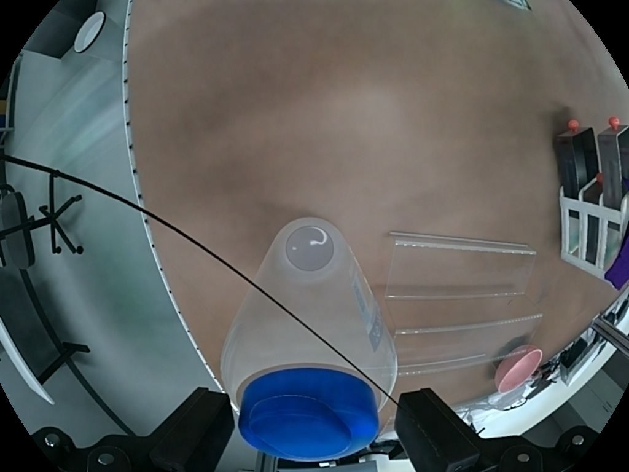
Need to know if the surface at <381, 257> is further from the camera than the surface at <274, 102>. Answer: yes
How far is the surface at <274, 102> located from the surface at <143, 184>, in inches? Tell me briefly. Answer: About 8.7 inches apart.
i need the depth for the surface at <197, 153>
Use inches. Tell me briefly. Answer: 10.8 inches, roughly.
